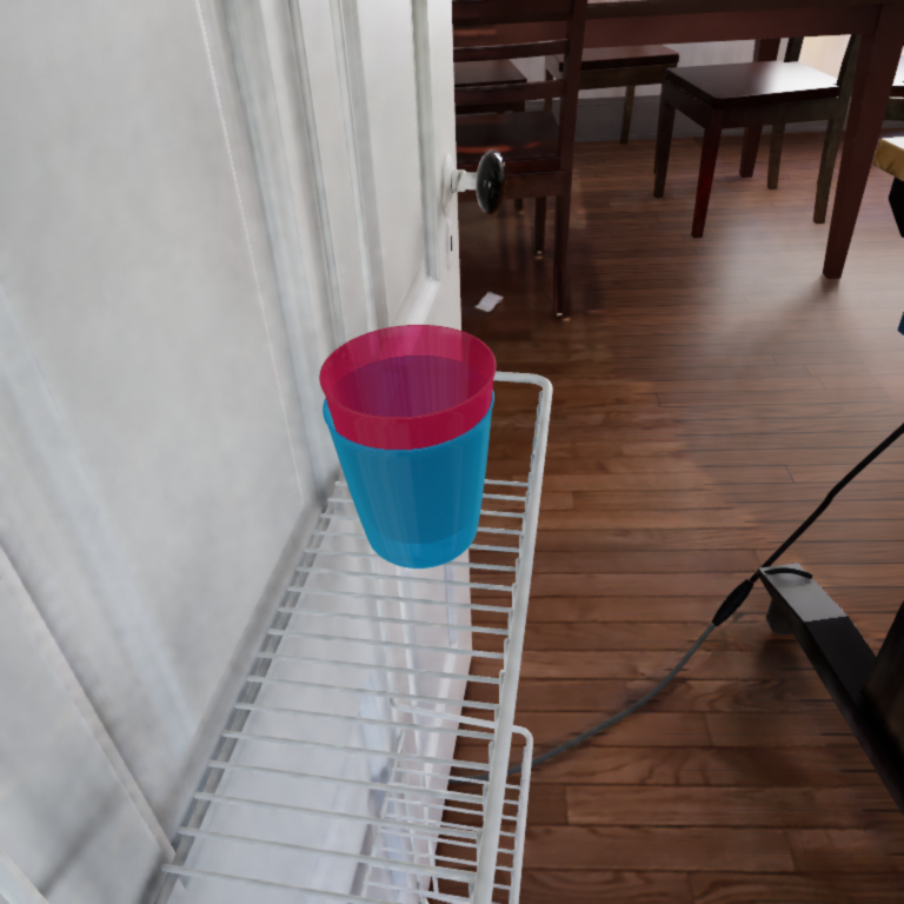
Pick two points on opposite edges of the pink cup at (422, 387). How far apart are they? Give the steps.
True span ≈ 7.8 cm
Endpoints: (321, 387), (493, 387)
Span in the image = 493 − 321 = 172 px
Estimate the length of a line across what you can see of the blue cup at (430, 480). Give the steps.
True span ≈ 6.3 cm
Endpoints: (347, 484), (484, 478)
Span in the image = √((484 − 347)² + (484 − 478)²) = 137 px
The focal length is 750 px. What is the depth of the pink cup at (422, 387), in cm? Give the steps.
Distance from the camera = focal length × true span ÷ span in the image = 750 × 7.8 ÷ 172 = 34.0 cm
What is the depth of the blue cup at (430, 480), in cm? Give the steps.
Distance from the camera = focal length × true span ÷ span in the image = 750 × 6.3 ÷ 137 = 34.5 cm
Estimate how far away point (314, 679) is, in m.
0.43
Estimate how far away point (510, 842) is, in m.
1.02
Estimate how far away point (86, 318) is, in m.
0.21
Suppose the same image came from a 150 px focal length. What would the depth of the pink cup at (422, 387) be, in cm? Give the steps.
Distance from the camera = focal length × true span ÷ span in the image = 150 × 7.8 ÷ 172 = 6.8 cm
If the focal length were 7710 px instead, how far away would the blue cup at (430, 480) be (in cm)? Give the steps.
Distance from the camera = focal length × true span ÷ span in the image = 7710 × 6.3 ÷ 137 = 354.5 cm
